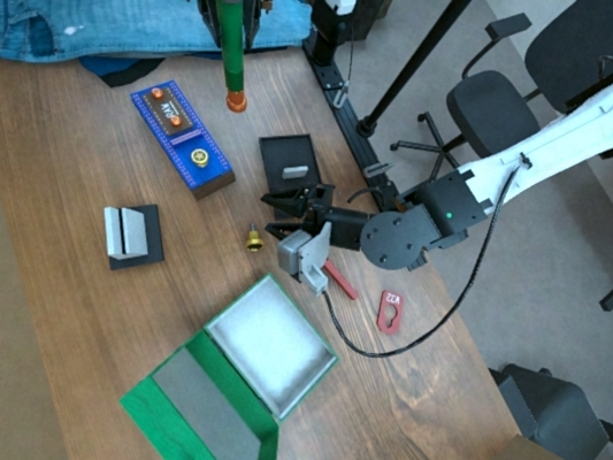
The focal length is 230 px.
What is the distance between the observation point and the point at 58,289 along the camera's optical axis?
0.425 meters

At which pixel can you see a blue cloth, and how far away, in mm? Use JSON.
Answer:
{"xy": [116, 64], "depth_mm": 527}

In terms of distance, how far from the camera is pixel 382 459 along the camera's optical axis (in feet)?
1.600

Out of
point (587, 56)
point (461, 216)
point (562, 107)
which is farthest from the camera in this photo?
point (562, 107)

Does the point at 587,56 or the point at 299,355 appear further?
the point at 587,56

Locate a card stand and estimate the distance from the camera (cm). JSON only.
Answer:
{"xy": [128, 246], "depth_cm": 41.7}

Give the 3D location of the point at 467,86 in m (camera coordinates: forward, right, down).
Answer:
(1.192, 0.822, -0.728)

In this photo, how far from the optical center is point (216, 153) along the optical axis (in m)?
0.485

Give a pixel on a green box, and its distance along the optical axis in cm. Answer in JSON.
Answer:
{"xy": [214, 426], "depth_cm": 34.5}

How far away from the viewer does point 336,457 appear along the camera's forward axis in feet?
1.540

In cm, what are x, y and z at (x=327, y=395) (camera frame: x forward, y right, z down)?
(49.0, 4.4, 34.6)

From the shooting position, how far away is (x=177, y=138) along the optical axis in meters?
0.458

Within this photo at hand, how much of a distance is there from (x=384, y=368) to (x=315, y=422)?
7.26 inches

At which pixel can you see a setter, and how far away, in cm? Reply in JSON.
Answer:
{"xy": [230, 44], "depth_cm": 23.8}

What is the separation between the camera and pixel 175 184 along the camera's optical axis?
1.678 feet

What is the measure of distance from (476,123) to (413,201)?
120.8 cm

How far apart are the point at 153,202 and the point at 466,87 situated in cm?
148.7

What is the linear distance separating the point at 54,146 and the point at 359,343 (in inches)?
30.00

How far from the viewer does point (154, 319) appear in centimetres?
44.9

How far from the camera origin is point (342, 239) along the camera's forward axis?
1.019 ft

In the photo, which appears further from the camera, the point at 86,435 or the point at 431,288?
the point at 431,288
